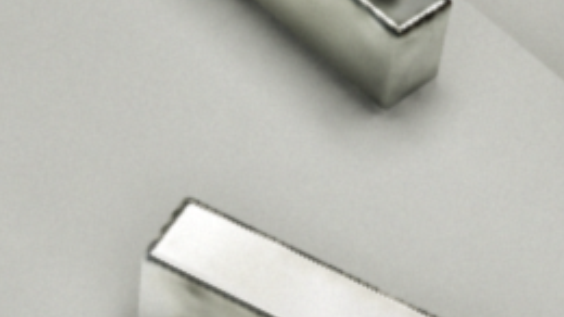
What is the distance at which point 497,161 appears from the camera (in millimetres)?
265

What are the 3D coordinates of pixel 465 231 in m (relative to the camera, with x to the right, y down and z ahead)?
(0.023, 0.009, 0.258)

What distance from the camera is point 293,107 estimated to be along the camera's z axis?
0.27 m

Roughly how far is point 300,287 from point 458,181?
3.8 centimetres

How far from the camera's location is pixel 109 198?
256 mm

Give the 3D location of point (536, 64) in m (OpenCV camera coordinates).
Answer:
(0.034, -0.013, 0.276)

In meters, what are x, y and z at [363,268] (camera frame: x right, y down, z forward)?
(0.010, 0.013, 0.253)

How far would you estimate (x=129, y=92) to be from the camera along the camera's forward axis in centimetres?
26.7

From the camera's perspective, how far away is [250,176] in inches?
10.25

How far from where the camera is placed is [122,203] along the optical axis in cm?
25.6

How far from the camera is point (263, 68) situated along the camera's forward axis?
0.27 meters

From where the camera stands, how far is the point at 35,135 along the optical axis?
26.2 cm

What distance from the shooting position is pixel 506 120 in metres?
0.27
